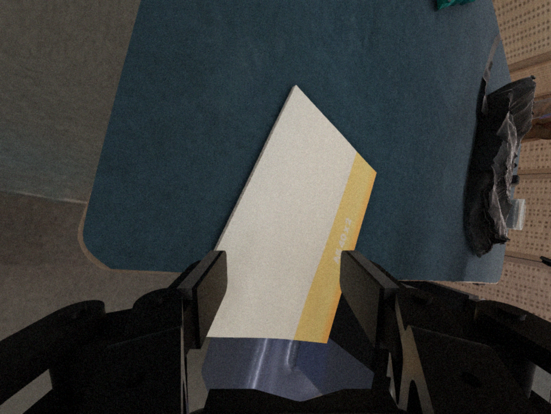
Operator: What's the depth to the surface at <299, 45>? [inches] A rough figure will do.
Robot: About 7 in.
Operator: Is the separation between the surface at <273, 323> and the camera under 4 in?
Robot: No.
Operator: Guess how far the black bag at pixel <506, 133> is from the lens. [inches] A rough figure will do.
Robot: About 19 in.
